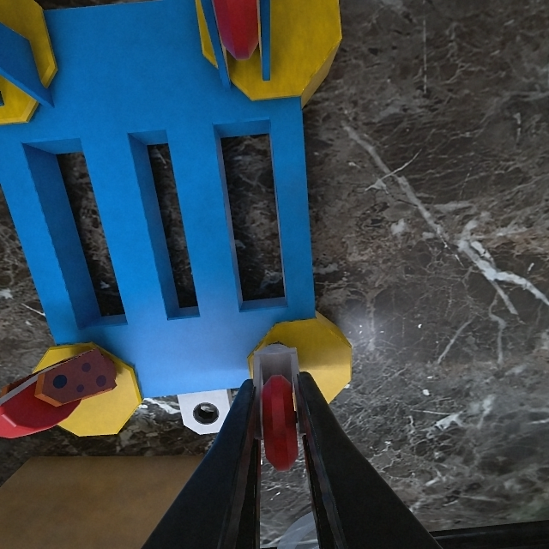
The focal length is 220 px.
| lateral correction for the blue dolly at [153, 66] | Left |
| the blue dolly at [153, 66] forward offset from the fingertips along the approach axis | 55 mm |
